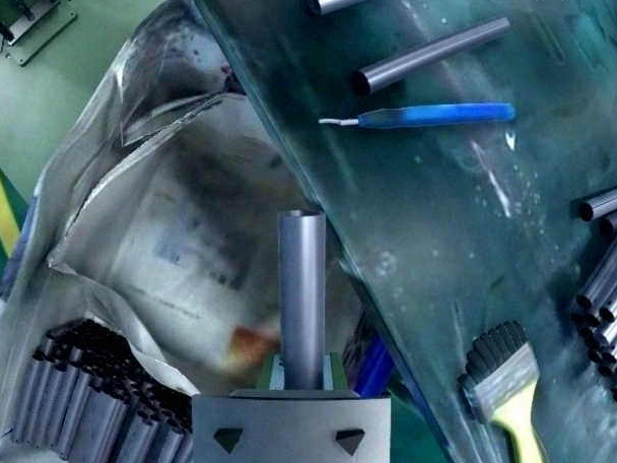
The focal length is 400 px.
the grey cylinder at (468, 41) ↔ the grey rod at (297, 237) distance: 20.5 cm.
the point at (392, 119) ↔ the point at (94, 334) distance: 59.2 cm.
the point at (17, 175) ↔ the point at (289, 43) distance: 72.3 cm.
